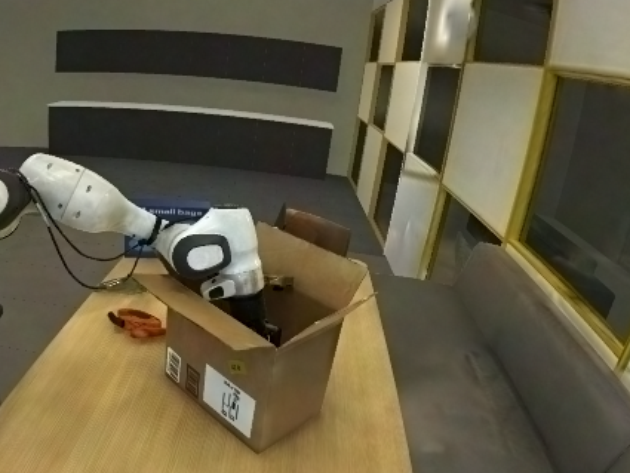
The camera is separated from point x=283, y=420 by 37.1 in.
In this photo, of point x=276, y=286 and point x=357, y=352, the one closer to the camera is point x=276, y=286.
The camera's distance to point x=11, y=401 comes out to 34.9 in.
Point x=137, y=304 lies at roughly 54.3 in from the camera.
